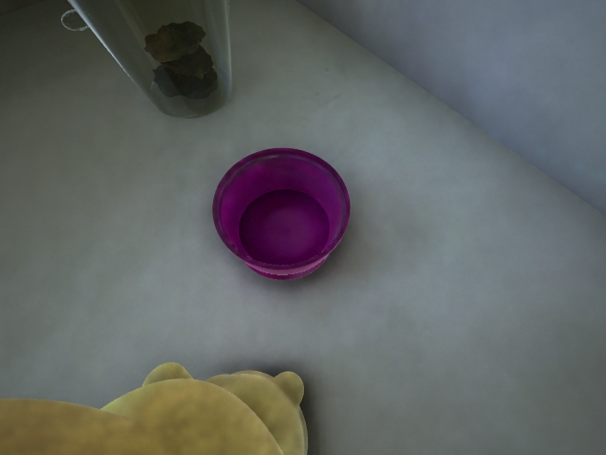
[INFO] the surface at (551, 367) depth value: 0.136 meters
[INFO] camera depth of the purple cup at pixel (283, 220): 0.159 meters
[INFO] the surface at (369, 157) → the surface at (437, 75) length: 0.080 meters
[INFO] depth of the surface at (29, 143): 0.181 meters
